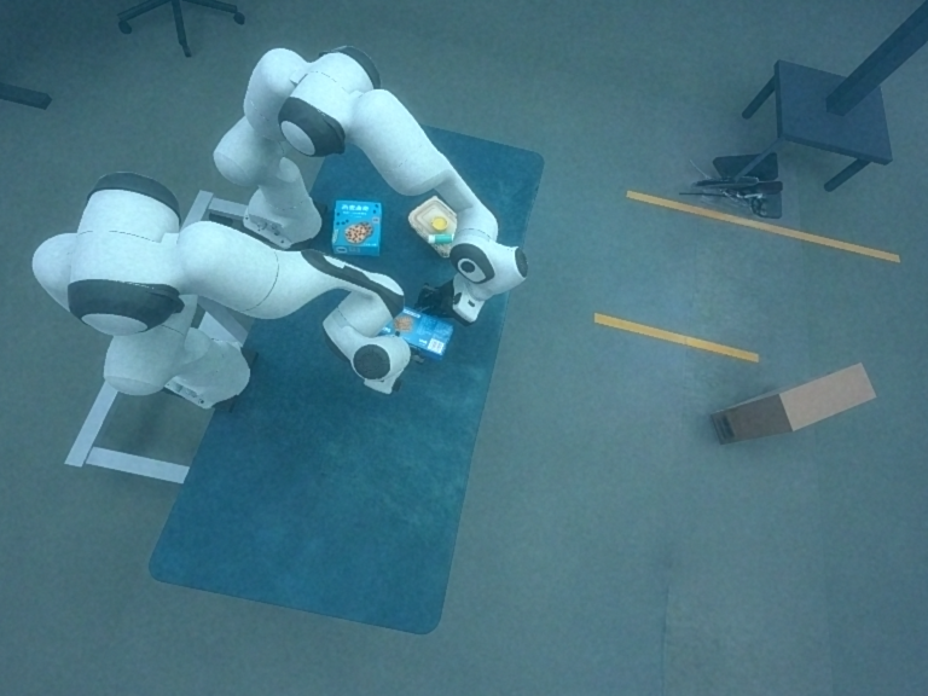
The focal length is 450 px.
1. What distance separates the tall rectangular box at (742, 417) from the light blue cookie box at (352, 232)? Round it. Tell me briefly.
Around 6 feet, point to point.
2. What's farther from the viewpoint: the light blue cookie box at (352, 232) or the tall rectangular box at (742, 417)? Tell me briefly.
The tall rectangular box, it's more distant.
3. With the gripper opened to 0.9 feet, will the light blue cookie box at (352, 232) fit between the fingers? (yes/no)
yes
